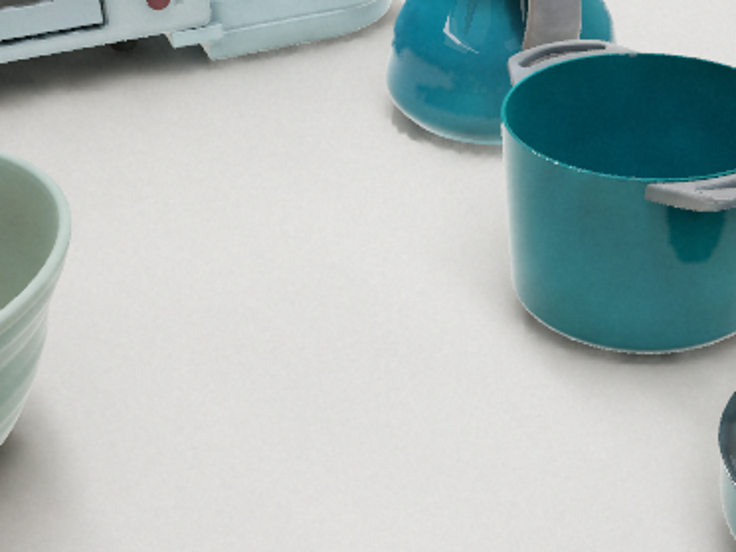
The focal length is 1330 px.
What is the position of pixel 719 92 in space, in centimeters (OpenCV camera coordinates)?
(14.6, -7.6, 54.1)

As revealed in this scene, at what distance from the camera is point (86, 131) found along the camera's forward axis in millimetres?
704

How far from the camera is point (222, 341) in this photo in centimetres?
53.7

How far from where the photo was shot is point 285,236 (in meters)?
0.601

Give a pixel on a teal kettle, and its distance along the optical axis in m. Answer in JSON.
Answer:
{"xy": [434, 74], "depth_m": 0.648}

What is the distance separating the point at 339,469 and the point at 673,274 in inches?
5.42

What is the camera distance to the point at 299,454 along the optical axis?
47.6cm

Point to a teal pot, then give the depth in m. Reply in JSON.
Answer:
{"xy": [624, 163], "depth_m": 0.575}

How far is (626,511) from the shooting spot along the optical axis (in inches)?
17.27

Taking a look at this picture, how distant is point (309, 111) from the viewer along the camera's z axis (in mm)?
708

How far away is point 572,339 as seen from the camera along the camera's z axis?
51.4 cm

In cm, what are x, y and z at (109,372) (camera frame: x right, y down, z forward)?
(-9.8, 3.6, 52.5)

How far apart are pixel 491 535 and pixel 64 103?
15.88 inches

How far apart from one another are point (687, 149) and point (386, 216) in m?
0.139

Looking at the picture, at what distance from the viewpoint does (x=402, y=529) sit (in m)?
0.441

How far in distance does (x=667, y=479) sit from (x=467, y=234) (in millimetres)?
176
